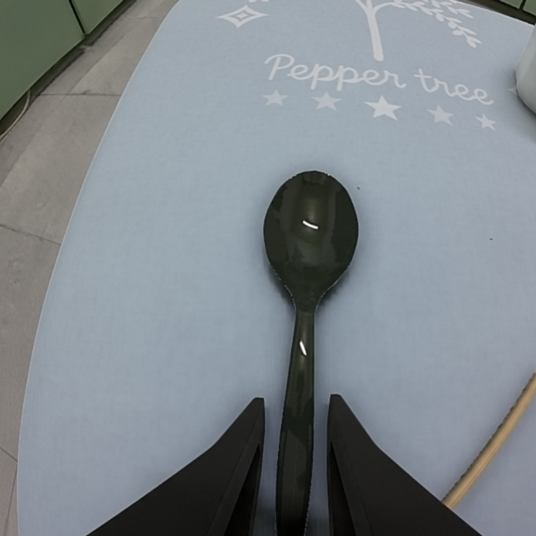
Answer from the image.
How far do I need to slide sideways to line up with pixel [172, 73] (centimeters)? Answer: 7.6 cm left
I need the distance between the fingertips and the black spoon at [301, 222]. (Unit: centimeters) Answer: 6.9 cm
Pixel [172, 73] is how far from the camera (centimeters)? Answer: 17.0 cm
left or right for pixel [529, 162] Answer: Right
Find: distance between gripper tips and pixel [312, 137]. (Unit: centimeters) Answer: 11.7 cm
Along the line the hand is pointing, how far ahead of the fingertips does pixel [529, 162] lie (centimeters)? Answer: 9.1 cm
